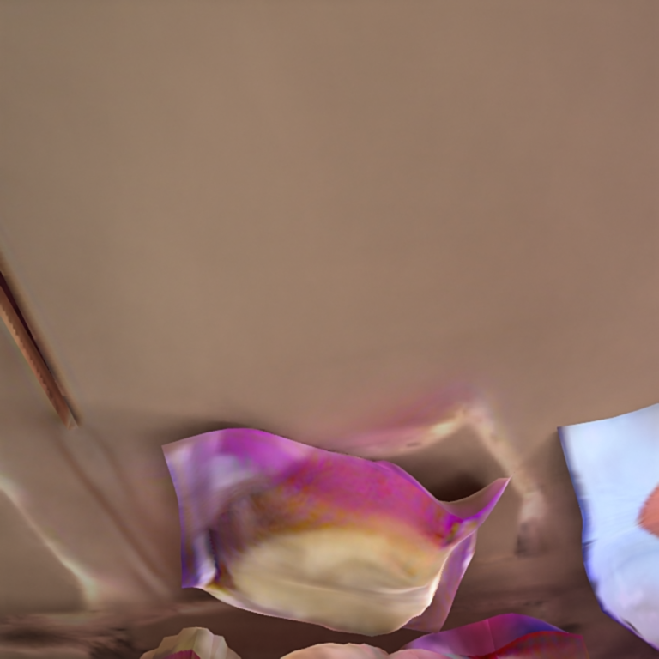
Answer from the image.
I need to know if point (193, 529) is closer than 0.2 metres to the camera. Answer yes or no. yes
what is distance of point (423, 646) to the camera 0.149 metres
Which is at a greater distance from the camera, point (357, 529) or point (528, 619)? point (528, 619)
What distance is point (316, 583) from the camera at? 0.127 metres
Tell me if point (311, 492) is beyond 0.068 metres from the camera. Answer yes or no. yes
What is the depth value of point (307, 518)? 0.120 metres
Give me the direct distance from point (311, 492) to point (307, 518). 0.004 metres
